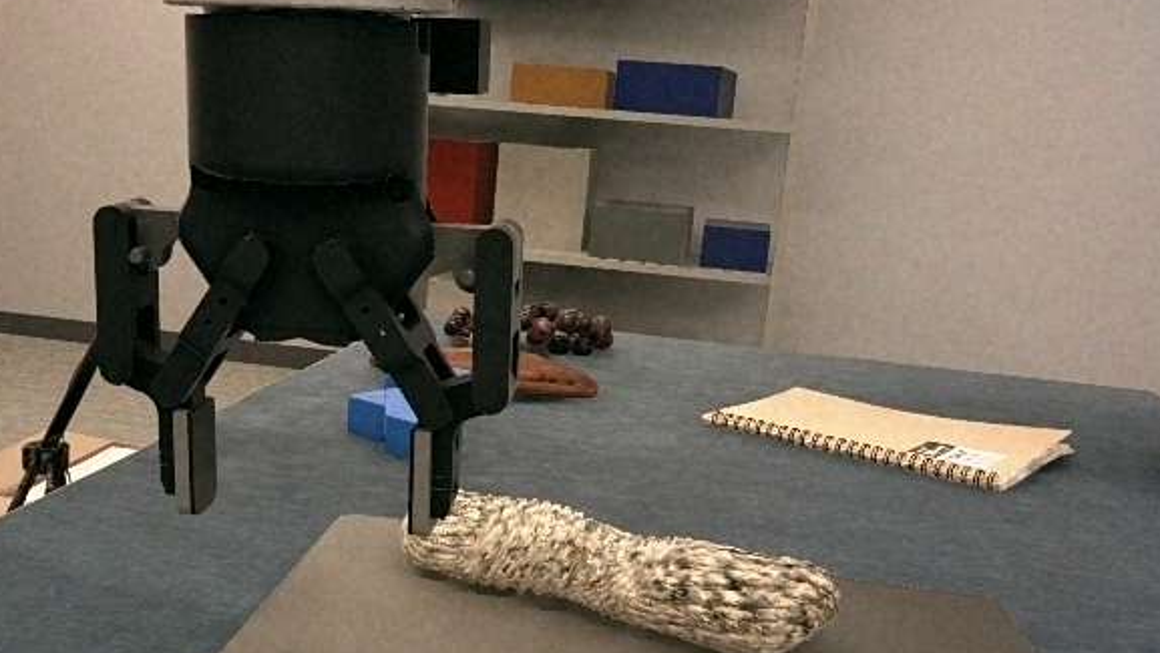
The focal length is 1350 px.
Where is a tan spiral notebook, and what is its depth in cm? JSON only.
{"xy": [957, 441], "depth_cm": 92.7}
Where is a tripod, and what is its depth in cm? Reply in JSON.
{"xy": [35, 459], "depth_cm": 148.0}
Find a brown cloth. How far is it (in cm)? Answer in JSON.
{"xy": [567, 380], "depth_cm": 103.2}
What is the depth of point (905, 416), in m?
1.005
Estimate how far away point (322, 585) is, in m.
0.548
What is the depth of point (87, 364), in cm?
141.6
